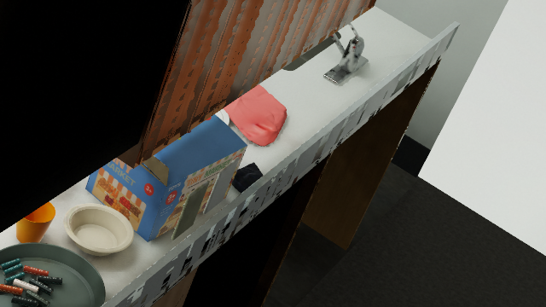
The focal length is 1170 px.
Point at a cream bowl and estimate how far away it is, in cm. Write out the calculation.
Pixel: (105, 235)
Opposite edges: (64, 229), (132, 229)
Span in the image = 132 - 64 = 68 px
Physical span ≈ 14.7 cm
Distance from the camera = focal length × physical span / span in the image = 1170 × 14.7 / 68 = 252.9 cm
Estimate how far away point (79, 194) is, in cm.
256.5
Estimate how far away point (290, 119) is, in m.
3.074
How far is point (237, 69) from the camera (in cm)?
207.7
